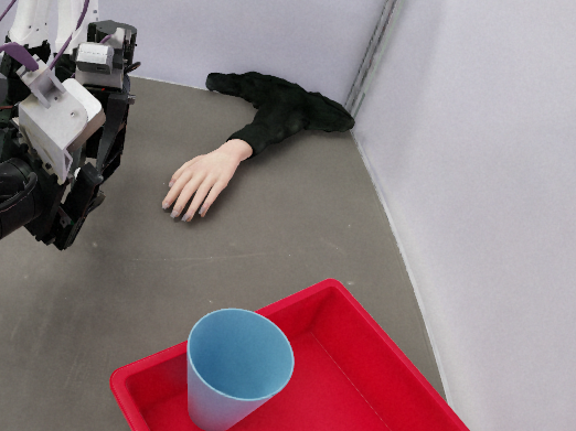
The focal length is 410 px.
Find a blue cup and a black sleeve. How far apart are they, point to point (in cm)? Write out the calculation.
Blue cup: pixel (235, 370), depth: about 39.7 cm
Black sleeve: pixel (287, 105), depth: about 89.8 cm
Offset across the image: about 43.7 cm
Depth offset = 89.8 - 39.7 = 50.1 cm
Total distance = sqrt(offset across the image^2 + depth offset^2) = sqrt(43.7^2 + 50.1^2) = 66.5 cm
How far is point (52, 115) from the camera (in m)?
0.266
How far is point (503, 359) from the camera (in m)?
0.441
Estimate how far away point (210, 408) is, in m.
0.323
